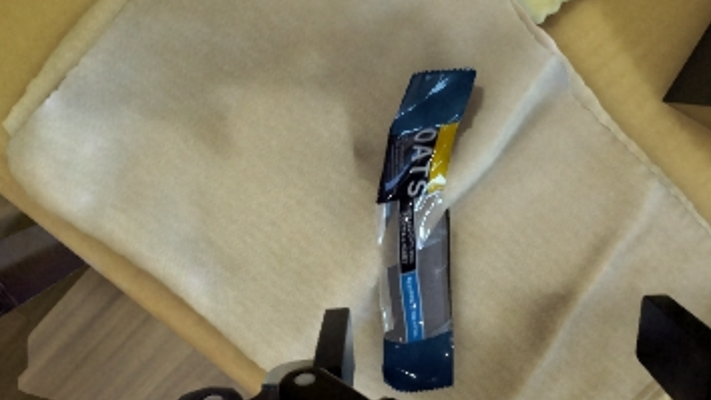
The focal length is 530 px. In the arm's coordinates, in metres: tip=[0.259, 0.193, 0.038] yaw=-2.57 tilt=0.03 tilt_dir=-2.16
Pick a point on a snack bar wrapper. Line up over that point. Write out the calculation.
Snack bar wrapper: pixel (408, 322)
Spot straight below the gripper: (446, 235)
Offset right in the picture ≈ -0.021 m
Offset up in the picture ≈ -0.040 m
Picture right, in the arm's axes = (cos(yaw), sin(yaw)) = (cos(-2.57), sin(-2.57)) = (-0.841, -0.541)
Picture up, in the arm's axes = (-sin(yaw), cos(yaw)) = (0.541, -0.841)
Move = offset right · picture right + offset up · picture up = -0.021 · (-0.841, -0.541) + (-0.040) · (0.541, -0.841) = (-0.004, 0.045) m
Target = tip + move = (0.259, 0.193) + (-0.004, 0.045) = (0.255, 0.238) m
Length of the move = √((-0.004)² + 0.045²) = 0.045 m
Lined up already (within 0.02 m)? 0.045 ≥ 0.02, so no
